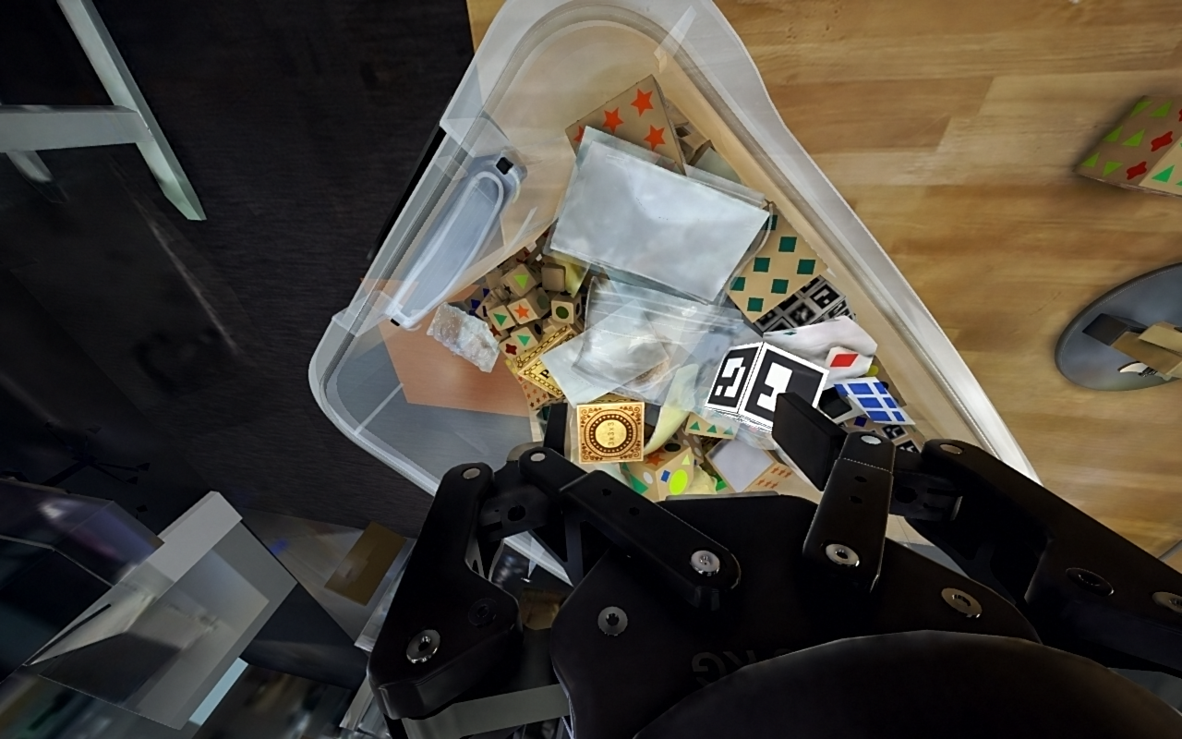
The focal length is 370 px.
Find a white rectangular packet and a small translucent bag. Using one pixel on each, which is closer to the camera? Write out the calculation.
White rectangular packet: at (693, 224), depth ≈ 22.6 cm
Small translucent bag: at (463, 336), depth ≈ 29.4 cm
Compare the depths: 22.6 < 29.4
Closer: white rectangular packet
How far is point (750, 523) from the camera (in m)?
0.086
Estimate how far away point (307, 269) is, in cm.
141.8
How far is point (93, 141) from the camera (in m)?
1.058
